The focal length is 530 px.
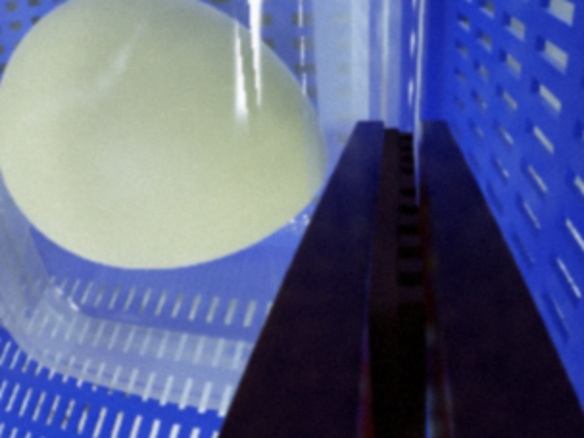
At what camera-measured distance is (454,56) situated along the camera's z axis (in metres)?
0.12

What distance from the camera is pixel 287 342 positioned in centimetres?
3.2

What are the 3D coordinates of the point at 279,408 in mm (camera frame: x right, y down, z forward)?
(-1, 10, 27)

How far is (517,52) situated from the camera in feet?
0.27

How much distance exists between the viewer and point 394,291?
3.6 cm

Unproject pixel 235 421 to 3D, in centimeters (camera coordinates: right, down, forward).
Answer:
(-0.3, 1.0, 2.6)

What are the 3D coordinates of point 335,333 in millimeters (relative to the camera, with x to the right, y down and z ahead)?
(3, 7, 32)

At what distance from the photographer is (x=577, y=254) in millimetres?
64

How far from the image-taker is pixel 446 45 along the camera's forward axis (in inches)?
5.21

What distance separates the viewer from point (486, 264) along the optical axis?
37 millimetres

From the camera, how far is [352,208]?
0.05 m

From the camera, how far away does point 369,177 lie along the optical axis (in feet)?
0.18
